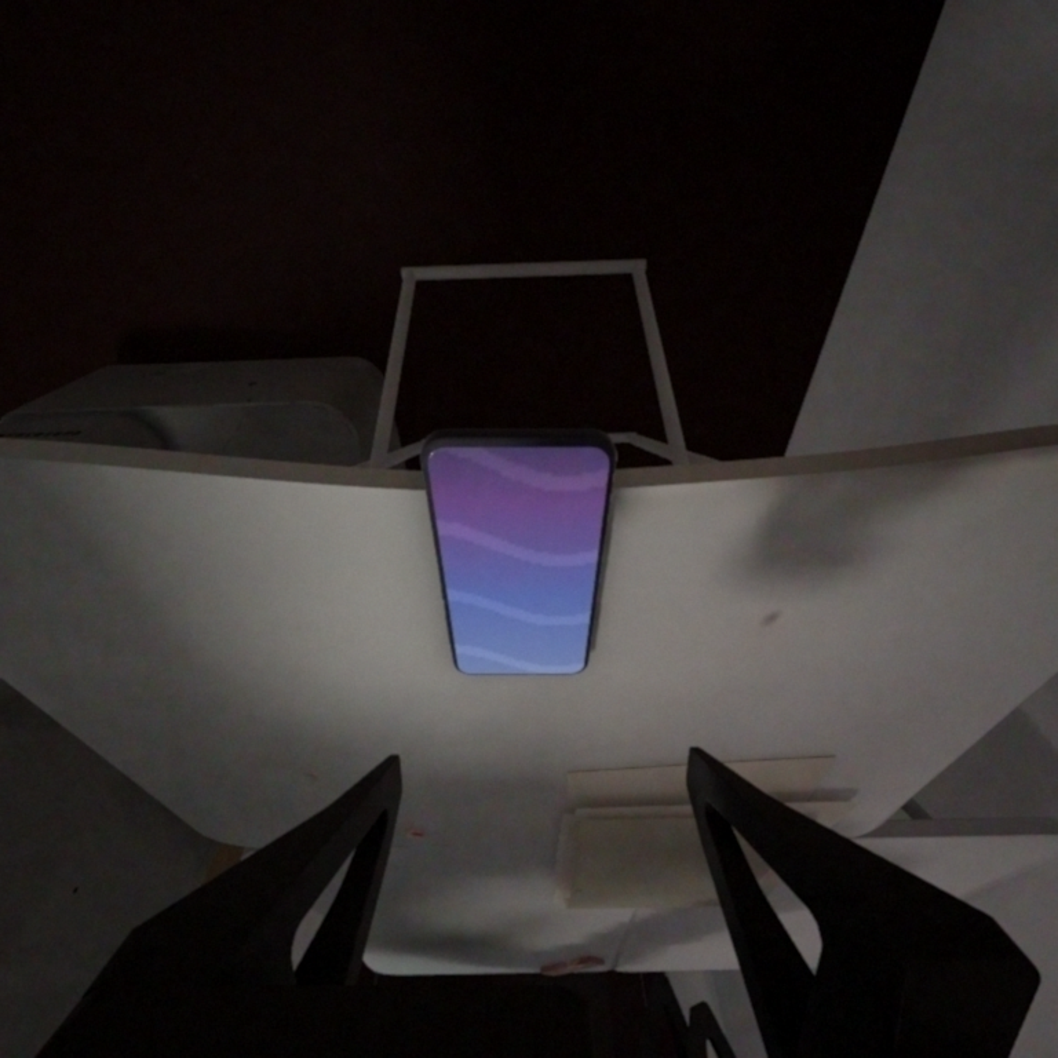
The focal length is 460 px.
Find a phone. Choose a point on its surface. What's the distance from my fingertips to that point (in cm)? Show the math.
Where the fingertips would meet: at (543, 767), depth ≈ 14.4 cm
Phone: at (496, 547), depth ≈ 18.7 cm
Forward = object depth − fingertip depth = 18.7 − 14.4 = 4.3 cm
Right of the fingertips ≈ -1.8 cm
Down from the fingertips ≈ -6.6 cm
Total distance = √(forward² + right² + down²) = √(4.3² + (-1.8)² + (-6.6)²) = 8.1 cm
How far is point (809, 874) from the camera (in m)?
0.084
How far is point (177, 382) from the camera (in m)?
0.700
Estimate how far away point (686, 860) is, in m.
0.406
